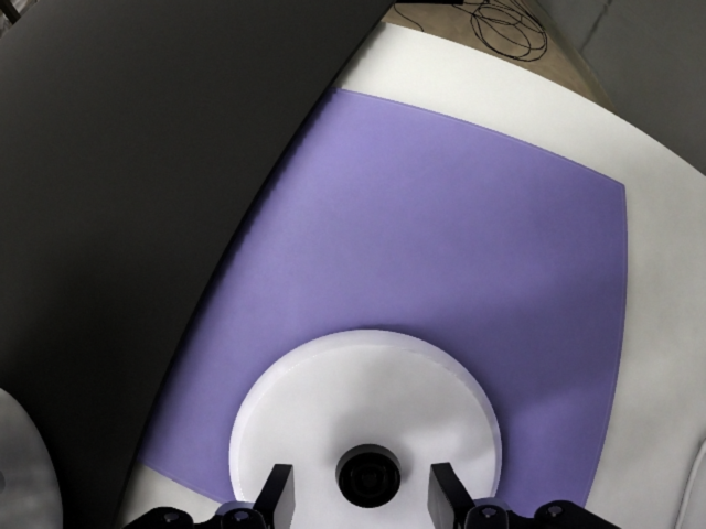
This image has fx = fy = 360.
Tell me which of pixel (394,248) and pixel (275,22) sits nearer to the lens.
pixel (394,248)
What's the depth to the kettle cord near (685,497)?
0.135 metres
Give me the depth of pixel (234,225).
0.185 metres
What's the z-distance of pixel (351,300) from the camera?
0.183 metres
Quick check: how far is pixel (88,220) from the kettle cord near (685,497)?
0.450 metres
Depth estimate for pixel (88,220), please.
0.188 metres
